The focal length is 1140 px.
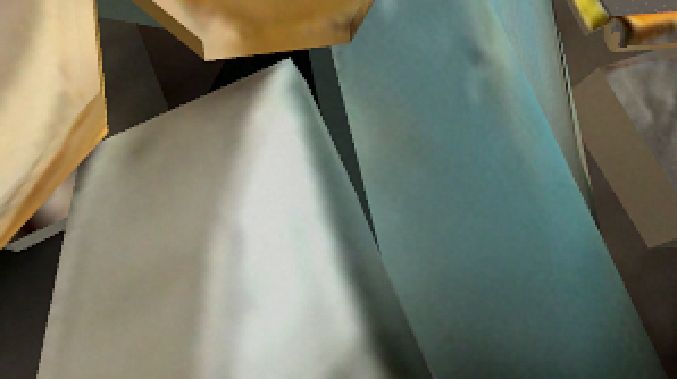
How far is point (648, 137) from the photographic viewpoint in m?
0.30

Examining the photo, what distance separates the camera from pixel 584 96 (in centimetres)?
31.9

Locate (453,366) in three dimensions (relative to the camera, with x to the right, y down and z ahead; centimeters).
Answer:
(1.8, 2.7, 17.5)

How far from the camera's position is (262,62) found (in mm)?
226

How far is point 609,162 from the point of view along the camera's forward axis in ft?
1.07

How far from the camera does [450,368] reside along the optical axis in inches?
6.89

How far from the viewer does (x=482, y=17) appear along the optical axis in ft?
0.64

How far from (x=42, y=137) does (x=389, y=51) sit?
0.08 m

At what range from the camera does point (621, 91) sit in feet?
0.99

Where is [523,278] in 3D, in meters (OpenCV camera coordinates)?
(0.030, 0.014, 0.182)

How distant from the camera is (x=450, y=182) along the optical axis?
0.19 metres

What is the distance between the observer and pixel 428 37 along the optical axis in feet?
0.64

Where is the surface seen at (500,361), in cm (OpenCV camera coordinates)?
(2.5, 2.7, 17.7)
